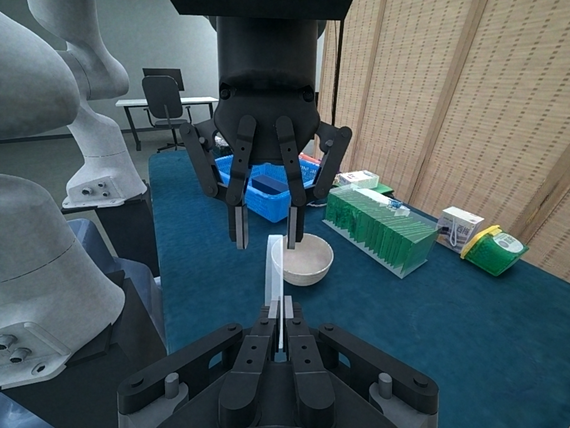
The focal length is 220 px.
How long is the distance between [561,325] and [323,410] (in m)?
0.544

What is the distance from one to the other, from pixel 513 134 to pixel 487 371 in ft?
3.038

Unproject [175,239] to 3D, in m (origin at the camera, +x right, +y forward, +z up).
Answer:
(-0.269, 0.548, -0.063)

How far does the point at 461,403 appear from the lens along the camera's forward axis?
27.7 centimetres

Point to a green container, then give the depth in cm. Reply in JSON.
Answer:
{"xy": [499, 251], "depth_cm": 43.2}

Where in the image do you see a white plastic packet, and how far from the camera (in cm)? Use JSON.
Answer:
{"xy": [369, 194], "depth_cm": 54.5}

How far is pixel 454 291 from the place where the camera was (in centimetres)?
42.2

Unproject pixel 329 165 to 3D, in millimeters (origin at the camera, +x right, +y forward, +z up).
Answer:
(35, 178, 38)

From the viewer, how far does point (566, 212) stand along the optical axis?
2.393 ft

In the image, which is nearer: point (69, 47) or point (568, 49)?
point (69, 47)

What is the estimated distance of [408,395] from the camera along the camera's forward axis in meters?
0.086

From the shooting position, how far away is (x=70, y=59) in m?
0.536

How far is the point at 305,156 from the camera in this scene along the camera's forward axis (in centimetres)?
93.5

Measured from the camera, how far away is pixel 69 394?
1.154 feet

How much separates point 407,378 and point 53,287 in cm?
39.9

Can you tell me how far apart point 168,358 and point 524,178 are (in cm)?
118.7

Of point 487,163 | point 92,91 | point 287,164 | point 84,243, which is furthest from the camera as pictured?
point 487,163

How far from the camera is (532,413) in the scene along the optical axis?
27.0cm

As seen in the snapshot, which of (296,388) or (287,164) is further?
(287,164)

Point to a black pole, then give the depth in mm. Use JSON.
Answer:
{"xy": [333, 103], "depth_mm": 1144}
